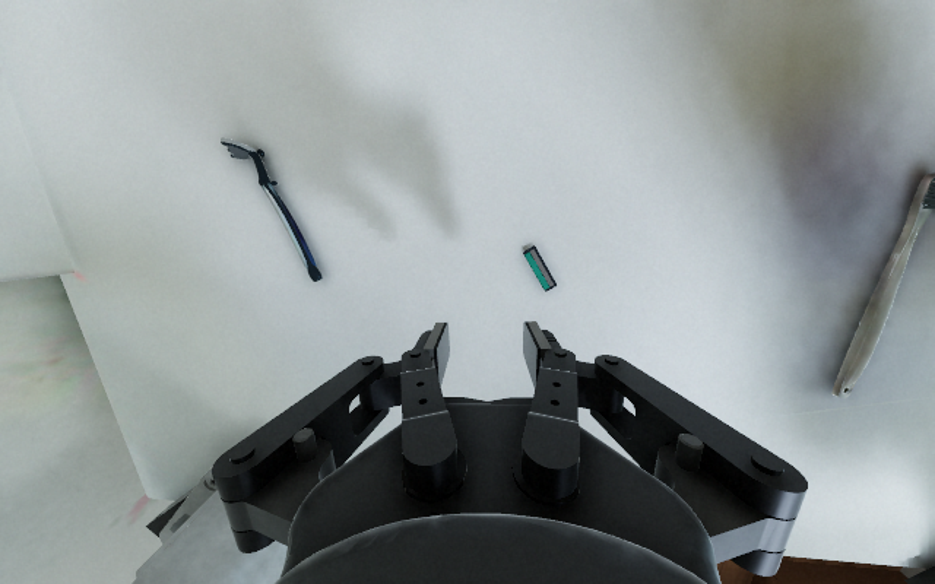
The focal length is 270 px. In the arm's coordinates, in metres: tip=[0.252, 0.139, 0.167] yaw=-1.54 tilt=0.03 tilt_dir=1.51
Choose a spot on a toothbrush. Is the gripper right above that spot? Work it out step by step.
Toothbrush: pixel (868, 323)
Where the gripper would land: (487, 299)
Error right in the image ≈ 0.293 m
Error up in the image ≈ -0.019 m
Image right, in the arm's axes = (cos(yaw), sin(yaw)) = (cos(-1.54), sin(-1.54)) = (0.031, -1.000)
Image up, in the arm's axes = (-sin(yaw), cos(yaw)) = (1.000, 0.031)
Move = error right × image right + error up × image up = 0.293 × (0.031, -1.000) + (-0.019) × (1.000, 0.031) = (-0.010, -0.294) m
Target = tip + move = (0.252, 0.139) + (-0.010, -0.294) = (0.242, -0.155) m
Distance to move = √((-0.010)² + (-0.294)²) = 0.294 m
Lined up (within 0.02 m)? 0.294 ≥ 0.02, so no
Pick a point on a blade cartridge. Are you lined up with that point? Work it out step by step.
Blade cartridge: pixel (548, 281)
Where the gripper would land: (487, 299)
Error right in the image ≈ 0.051 m
Error up in the image ≈ 0.016 m
Image right, in the arm's axes = (cos(yaw), sin(yaw)) = (cos(-1.54), sin(-1.54)) = (0.031, -1.000)
Image up, in the arm's axes = (-sin(yaw), cos(yaw)) = (1.000, 0.031)
Move = error right × image right + error up × image up = 0.051 × (0.031, -1.000) + 0.016 × (1.000, 0.031) = (0.018, -0.051) m
Target = tip + move = (0.252, 0.139) + (0.018, -0.051) = (0.270, 0.088) m
Distance to move = √(0.018² + (-0.051)²) = 0.054 m
Lined up (within 0.02 m)? 0.054 ≥ 0.02, so no
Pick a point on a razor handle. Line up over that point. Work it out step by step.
Razor handle: pixel (289, 225)
Where the gripper would land: (487, 299)
Error right in the image ≈ -0.162 m
Error up in the image ≈ 0.067 m
Image right, in the arm's axes = (cos(yaw), sin(yaw)) = (cos(-1.54), sin(-1.54)) = (0.031, -1.000)
Image up, in the arm's axes = (-sin(yaw), cos(yaw)) = (1.000, 0.031)
Move = error right × image right + error up × image up = -0.162 × (0.031, -1.000) + 0.067 × (1.000, 0.031) = (0.062, 0.164) m
Target = tip + move = (0.252, 0.139) + (0.062, 0.164) = (0.314, 0.303) m
Distance to move = √(0.062² + 0.164²) = 0.175 m
Already lined up (within 0.02 m)? 0.175 ≥ 0.02, so no
